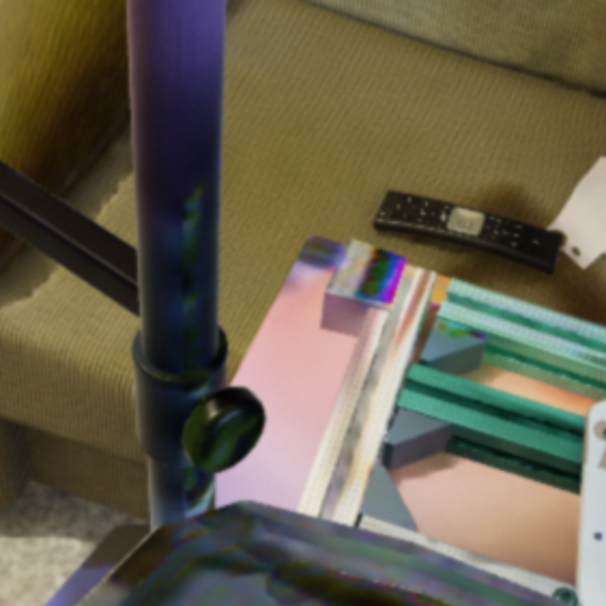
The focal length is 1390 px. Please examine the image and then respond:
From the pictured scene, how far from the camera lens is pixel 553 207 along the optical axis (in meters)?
1.510

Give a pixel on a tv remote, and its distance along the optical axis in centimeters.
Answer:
[488, 226], 144.5 centimeters

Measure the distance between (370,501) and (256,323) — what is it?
20.19 inches

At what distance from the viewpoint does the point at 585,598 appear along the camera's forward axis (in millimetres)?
831

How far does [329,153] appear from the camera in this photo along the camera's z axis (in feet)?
5.055

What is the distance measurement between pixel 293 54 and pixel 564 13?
0.321 meters

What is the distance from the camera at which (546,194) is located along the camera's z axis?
152.6cm

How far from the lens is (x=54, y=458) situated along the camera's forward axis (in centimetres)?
161.9

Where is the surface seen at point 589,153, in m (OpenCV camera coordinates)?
(0.329, -0.171, 1.572)

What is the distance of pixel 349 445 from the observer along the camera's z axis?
914mm

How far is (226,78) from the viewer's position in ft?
5.260

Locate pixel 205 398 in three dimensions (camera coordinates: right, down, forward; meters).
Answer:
(-0.044, 0.043, 0.637)

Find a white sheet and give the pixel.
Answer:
(596, 218)

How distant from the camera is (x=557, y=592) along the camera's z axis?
0.834 m

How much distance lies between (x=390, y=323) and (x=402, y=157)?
0.600 m
